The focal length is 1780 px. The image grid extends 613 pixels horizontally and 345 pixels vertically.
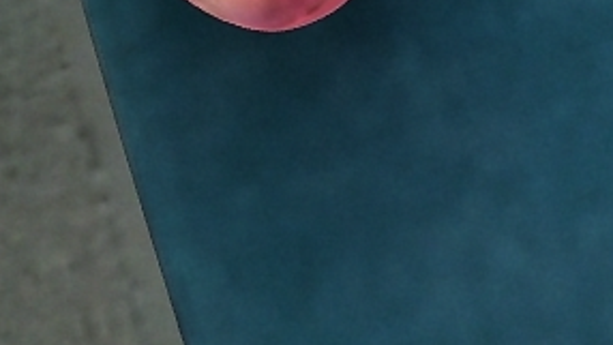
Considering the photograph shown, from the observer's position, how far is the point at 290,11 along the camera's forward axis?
1.147ft

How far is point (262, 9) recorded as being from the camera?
349 mm

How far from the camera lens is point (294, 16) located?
1.152 feet

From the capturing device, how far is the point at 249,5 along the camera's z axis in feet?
1.145
